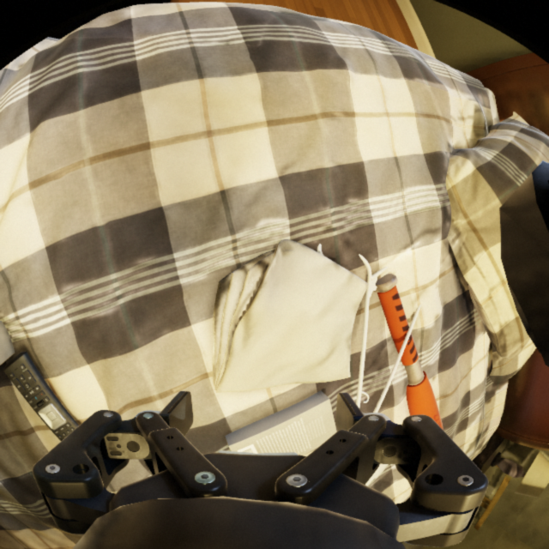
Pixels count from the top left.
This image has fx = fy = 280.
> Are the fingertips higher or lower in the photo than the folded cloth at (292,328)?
lower
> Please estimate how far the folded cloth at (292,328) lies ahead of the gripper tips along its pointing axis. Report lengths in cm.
19.8 cm
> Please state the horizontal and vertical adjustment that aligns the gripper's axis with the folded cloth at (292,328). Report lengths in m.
0.030 m right / 0.017 m up
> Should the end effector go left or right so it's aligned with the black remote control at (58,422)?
left
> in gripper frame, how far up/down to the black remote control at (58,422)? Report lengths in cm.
11.9 cm down
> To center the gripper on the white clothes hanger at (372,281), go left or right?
right
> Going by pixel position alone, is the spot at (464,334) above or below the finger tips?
above
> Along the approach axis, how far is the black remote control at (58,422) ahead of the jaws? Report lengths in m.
0.106 m
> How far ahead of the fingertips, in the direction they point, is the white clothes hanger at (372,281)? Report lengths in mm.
263 mm
